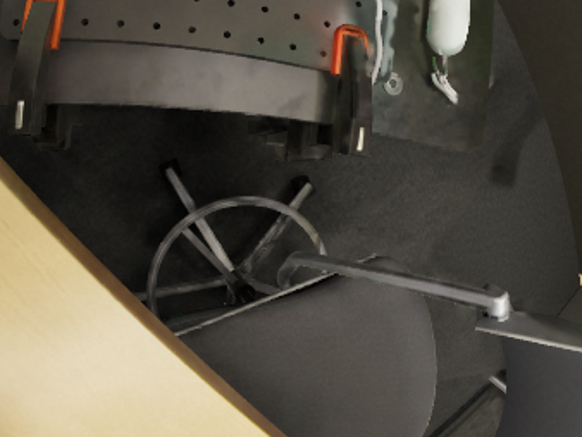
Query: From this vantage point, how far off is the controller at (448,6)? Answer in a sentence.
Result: The distance between the camera and the controller at (448,6) comes out to 32.1 cm.
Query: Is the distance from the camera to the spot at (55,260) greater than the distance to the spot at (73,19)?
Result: No.
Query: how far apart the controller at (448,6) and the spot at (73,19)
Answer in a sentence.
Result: distance from the controller at (448,6) to the spot at (73,19) is roughly 30.2 cm
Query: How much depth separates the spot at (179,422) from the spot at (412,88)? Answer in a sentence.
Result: How much farther the spot at (412,88) is than the spot at (179,422) from the camera: 12.6 cm.
